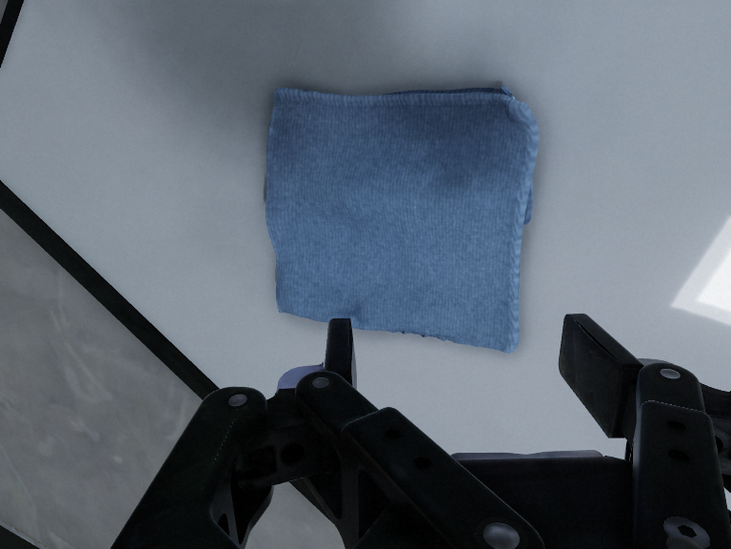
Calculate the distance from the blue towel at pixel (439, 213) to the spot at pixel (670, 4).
5.5in

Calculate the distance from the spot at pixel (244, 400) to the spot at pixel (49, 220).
14.2in

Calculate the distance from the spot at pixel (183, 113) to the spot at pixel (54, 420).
14.1in

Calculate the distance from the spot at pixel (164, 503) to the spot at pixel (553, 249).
9.6in

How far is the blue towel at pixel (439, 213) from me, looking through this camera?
10.7in

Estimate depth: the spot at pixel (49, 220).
15.1in

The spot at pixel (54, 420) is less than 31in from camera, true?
Yes

